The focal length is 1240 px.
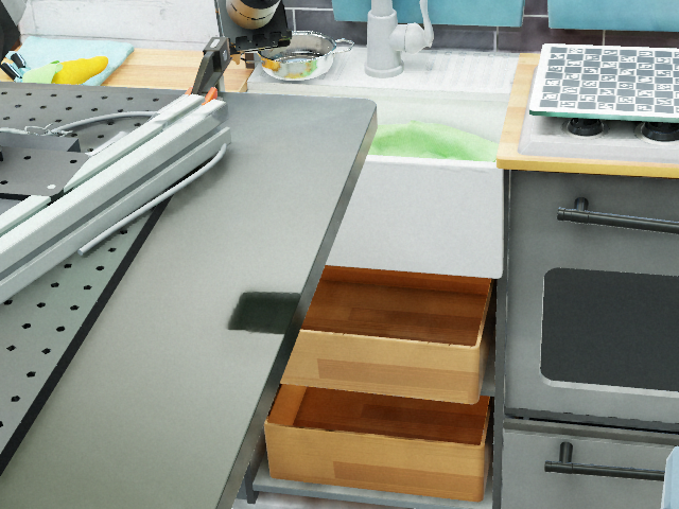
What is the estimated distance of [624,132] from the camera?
1340mm

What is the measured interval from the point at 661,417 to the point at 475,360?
24.0 cm

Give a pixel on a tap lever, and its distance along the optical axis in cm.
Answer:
[416, 34], 149.1 cm

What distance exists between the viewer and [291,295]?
2.959 ft

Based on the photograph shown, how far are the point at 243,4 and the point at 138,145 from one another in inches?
14.88

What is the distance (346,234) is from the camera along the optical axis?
56.32 inches

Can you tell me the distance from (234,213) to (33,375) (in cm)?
24.4

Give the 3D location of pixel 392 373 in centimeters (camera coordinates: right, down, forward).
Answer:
(6.4, 14.6, 152.5)

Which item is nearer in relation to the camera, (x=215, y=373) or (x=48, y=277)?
(x=215, y=373)

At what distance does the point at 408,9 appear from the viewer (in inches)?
60.13

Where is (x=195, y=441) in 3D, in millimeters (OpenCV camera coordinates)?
(-89, 116, 773)

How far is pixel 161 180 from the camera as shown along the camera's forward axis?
1.007 metres

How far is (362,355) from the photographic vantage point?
4.987 feet

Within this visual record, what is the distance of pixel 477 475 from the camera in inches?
63.61

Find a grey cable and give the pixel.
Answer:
[221, 153]

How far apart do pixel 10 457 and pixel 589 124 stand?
30.92 inches

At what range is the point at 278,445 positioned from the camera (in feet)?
5.458

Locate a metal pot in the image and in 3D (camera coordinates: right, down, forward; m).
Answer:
(302, 53), at (-0.047, -0.256, 1.584)

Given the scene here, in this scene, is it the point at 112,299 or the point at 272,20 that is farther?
the point at 272,20

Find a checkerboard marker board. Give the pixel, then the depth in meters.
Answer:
(631, 91), 1.354 meters

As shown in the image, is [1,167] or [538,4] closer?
[1,167]
